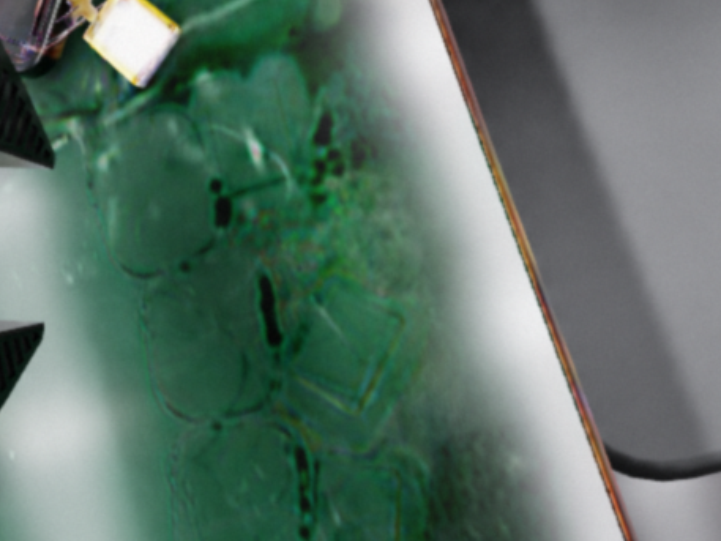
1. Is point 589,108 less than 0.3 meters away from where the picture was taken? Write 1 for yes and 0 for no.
0
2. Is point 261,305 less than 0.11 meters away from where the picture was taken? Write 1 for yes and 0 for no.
0
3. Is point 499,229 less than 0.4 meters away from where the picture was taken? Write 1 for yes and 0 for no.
1
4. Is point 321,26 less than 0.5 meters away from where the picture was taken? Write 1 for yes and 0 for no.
1
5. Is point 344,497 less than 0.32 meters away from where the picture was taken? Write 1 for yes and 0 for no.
1
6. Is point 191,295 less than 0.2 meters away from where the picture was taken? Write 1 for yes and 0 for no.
0
